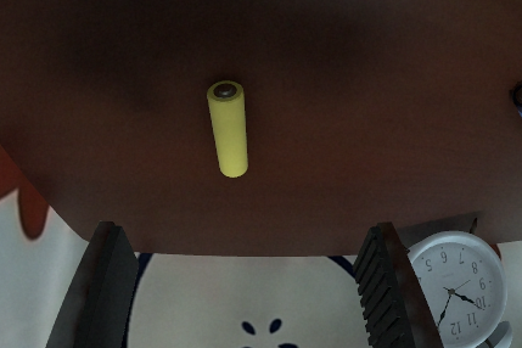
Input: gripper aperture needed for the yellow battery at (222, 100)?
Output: 1.4 centimetres
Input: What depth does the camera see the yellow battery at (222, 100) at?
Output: 11.0 centimetres
